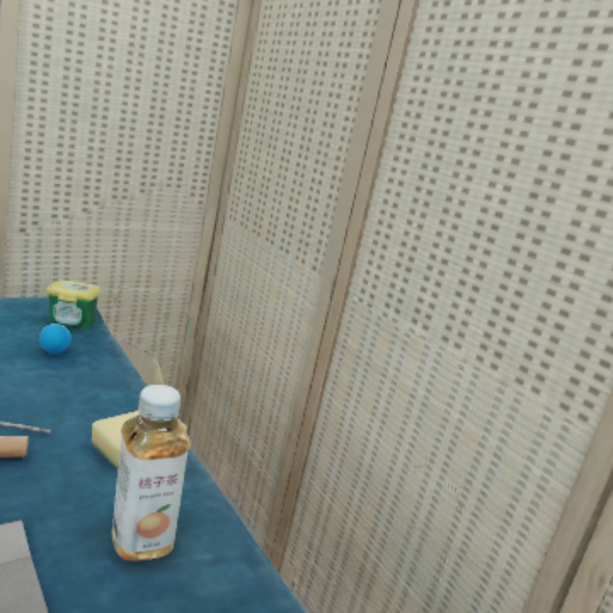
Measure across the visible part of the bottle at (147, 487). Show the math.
True size ~ 6.8 cm
Opposite edges: (116, 485), (182, 491)
Apparent size = sqrt((182 - 116)**2 + (491 - 485)**2) = 66 px
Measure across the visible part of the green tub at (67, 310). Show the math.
True size ~ 8.3 cm
Opposite edges: (49, 310), (95, 314)
Apparent size = sqrt((95 - 49)**2 + (314 - 310)**2) = 46 px
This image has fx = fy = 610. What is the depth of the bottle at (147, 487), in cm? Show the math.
Depth = focal length * true size / apparent size = 610 * 6.8 / 66 = 62.8 cm
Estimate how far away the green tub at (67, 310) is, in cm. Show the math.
Depth = focal length * true size / apparent size = 610 * 8.3 / 46 = 110.1 cm
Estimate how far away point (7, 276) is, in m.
1.247
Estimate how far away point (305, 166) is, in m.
1.094
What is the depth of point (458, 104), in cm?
78.2
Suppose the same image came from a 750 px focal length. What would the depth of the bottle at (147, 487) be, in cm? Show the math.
Depth = focal length * true size / apparent size = 750 * 6.8 / 66 = 77.3 cm
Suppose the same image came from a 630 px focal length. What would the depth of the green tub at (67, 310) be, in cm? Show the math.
Depth = focal length * true size / apparent size = 630 * 8.3 / 46 = 113.7 cm
